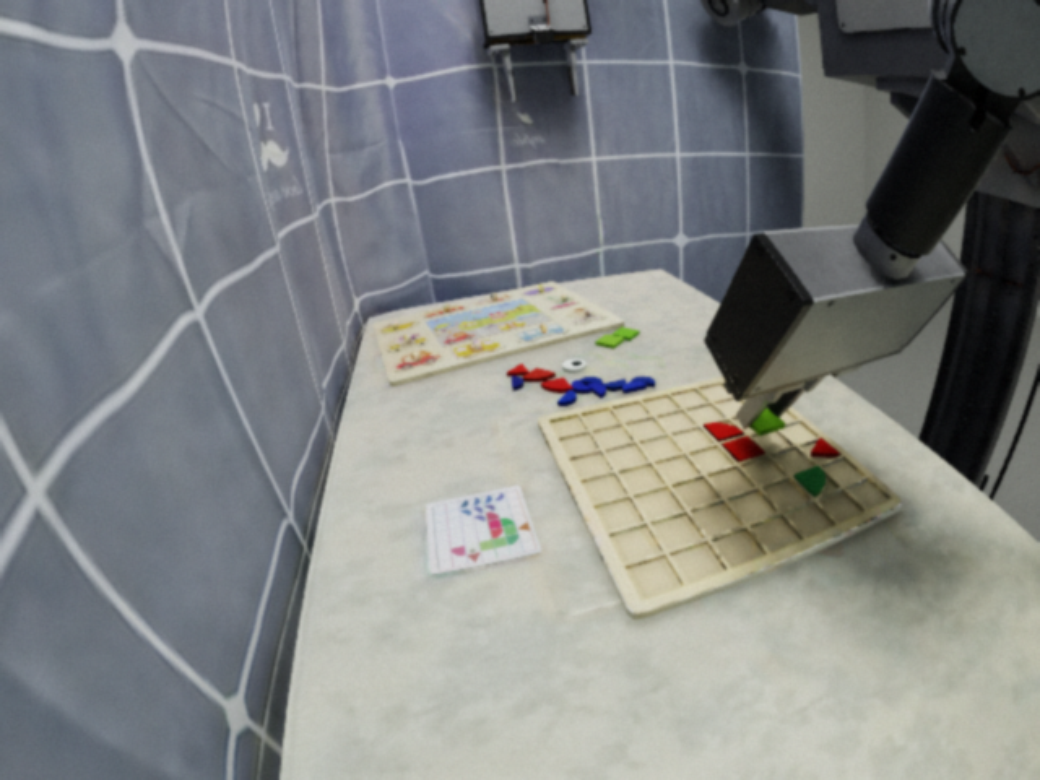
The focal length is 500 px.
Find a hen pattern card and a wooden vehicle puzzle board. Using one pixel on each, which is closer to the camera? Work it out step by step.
Hen pattern card: pixel (491, 538), depth ≈ 31.9 cm
Wooden vehicle puzzle board: pixel (463, 332), depth ≈ 63.7 cm
Compare the depths: 31.9 < 63.7
Closer to the camera: hen pattern card
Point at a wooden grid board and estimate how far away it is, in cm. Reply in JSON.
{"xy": [701, 533], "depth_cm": 29.3}
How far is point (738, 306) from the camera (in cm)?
23.2
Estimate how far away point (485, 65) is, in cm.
64.1
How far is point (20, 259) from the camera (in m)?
0.11
